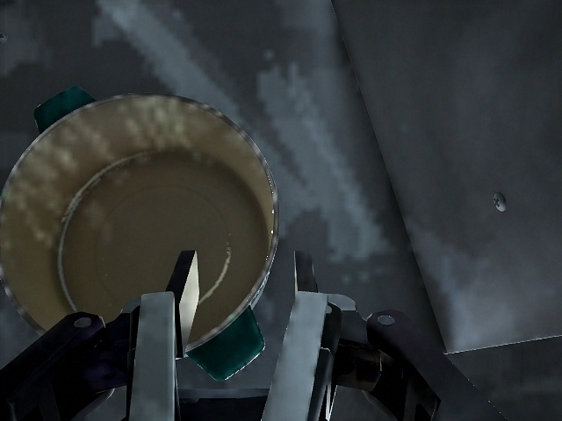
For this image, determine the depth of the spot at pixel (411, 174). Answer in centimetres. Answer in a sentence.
From the viewpoint of this photo, the spot at pixel (411, 174) is 27.1 cm away.
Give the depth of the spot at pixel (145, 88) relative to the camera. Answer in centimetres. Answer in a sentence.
The range from the camera to the spot at pixel (145, 88) is 32.0 cm.
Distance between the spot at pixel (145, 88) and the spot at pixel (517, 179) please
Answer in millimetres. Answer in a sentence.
The 3D distance between the spot at pixel (145, 88) and the spot at pixel (517, 179) comes to 226 mm.
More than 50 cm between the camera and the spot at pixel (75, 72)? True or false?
False.
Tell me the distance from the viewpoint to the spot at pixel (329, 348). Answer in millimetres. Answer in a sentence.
The estimated depth of the spot at pixel (329, 348) from the camera is 143 mm.
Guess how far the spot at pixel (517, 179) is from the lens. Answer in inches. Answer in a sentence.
Seen from the camera, the spot at pixel (517, 179) lies at a depth of 6.9 in.
